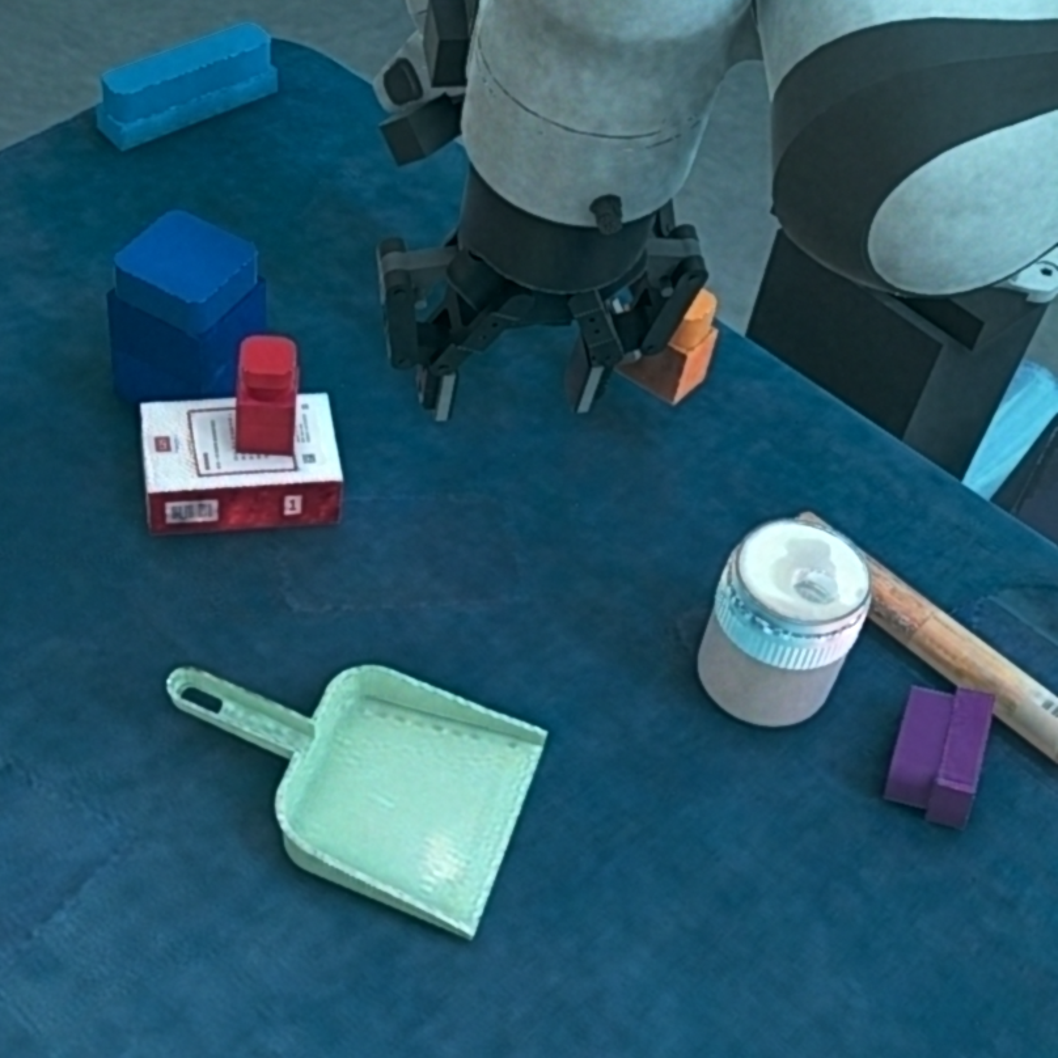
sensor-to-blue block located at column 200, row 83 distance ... 114.0 cm
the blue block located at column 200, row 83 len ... 12.8 cm
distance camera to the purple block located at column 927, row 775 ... 82.9 cm
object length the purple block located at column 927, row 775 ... 6.1 cm
